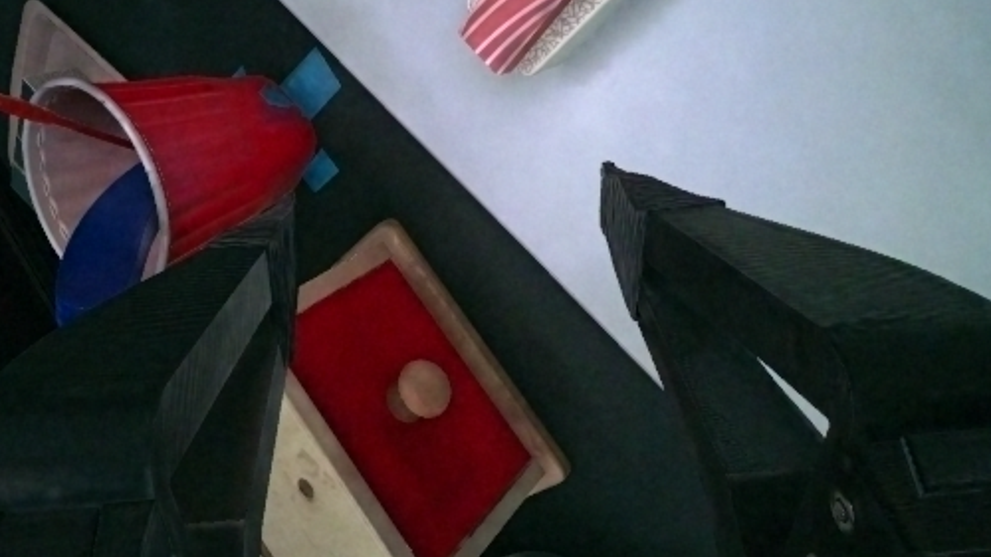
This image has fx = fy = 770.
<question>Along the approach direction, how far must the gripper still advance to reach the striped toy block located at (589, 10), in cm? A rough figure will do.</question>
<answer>Approx. 12 cm.</answer>
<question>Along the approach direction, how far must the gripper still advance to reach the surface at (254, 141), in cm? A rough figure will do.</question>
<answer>Approx. 18 cm.</answer>
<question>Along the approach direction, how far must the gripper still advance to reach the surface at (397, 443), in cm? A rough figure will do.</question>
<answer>Approx. 7 cm.</answer>
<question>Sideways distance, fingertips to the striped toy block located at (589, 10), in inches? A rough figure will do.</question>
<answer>My estimate is 2 in to the right.</answer>
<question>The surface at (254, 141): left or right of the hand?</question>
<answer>Left, as far as I can tell.</answer>
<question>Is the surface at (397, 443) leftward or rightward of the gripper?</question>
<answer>I'd say left.</answer>
